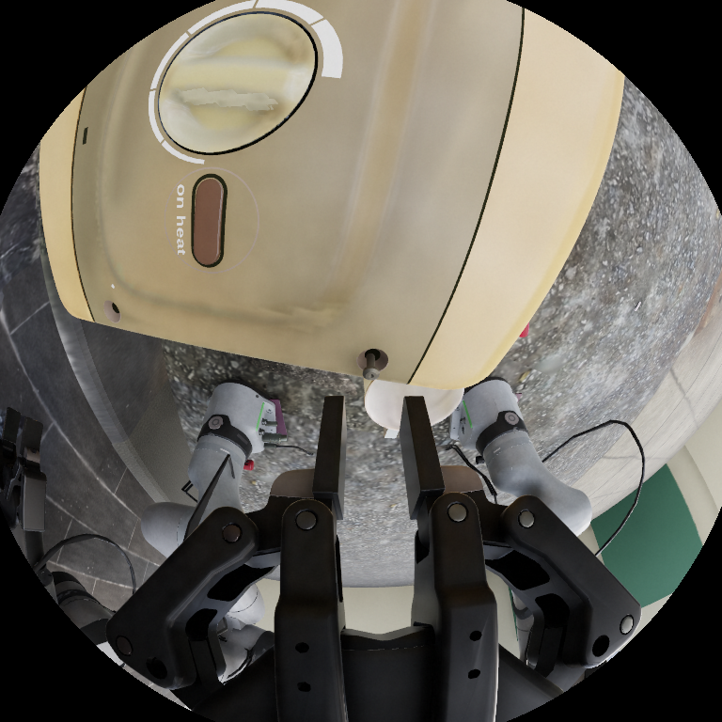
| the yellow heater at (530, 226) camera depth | 80 millimetres |
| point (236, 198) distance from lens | 66 millimetres |
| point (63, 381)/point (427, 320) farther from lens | point (63, 381) |
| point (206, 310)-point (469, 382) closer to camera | point (206, 310) |
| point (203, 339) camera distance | 110 millimetres |
